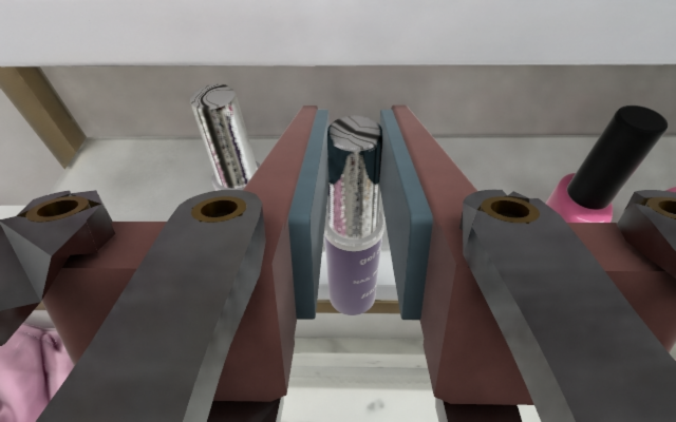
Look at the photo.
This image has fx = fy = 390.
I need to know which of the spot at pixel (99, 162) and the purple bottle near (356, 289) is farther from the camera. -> spot at pixel (99, 162)
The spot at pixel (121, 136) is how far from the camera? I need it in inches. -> 10.0
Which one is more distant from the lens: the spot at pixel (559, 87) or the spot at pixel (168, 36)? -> spot at pixel (559, 87)
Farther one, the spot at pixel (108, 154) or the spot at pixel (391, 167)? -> spot at pixel (108, 154)
